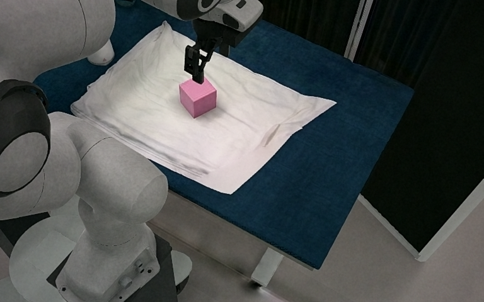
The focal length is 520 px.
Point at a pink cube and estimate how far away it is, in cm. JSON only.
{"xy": [201, 103], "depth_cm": 130.5}
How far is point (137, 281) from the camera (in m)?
1.075
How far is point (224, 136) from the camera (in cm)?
131.0
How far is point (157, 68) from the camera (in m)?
1.425
